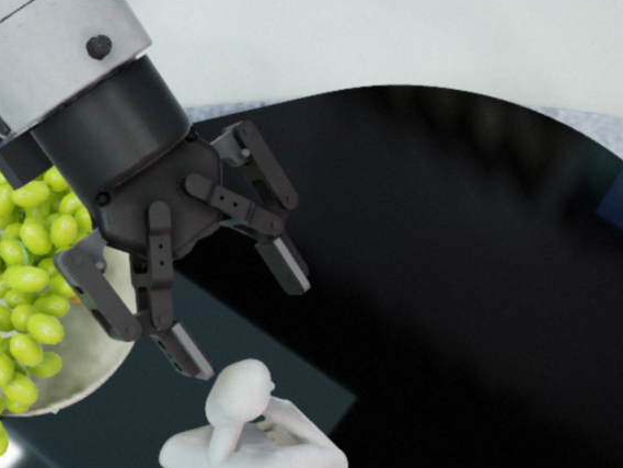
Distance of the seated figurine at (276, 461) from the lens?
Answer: Roughly 52.3 cm
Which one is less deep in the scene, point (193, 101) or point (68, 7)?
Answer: Point (68, 7)
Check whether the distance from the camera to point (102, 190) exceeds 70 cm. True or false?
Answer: False
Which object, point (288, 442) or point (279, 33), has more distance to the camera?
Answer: Point (279, 33)
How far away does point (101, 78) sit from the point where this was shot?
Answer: Roughly 43.5 cm
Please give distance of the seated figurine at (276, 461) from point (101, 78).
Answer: Roughly 24.9 cm
